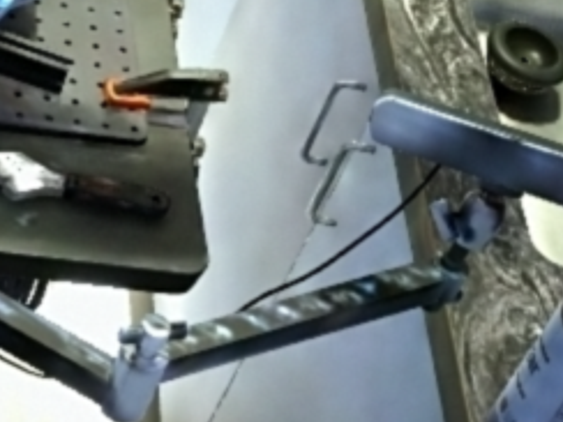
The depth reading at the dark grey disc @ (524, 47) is 1.88 meters.
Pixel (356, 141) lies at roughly 1.70 meters from the camera.
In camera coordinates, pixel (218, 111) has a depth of 2.17 meters.
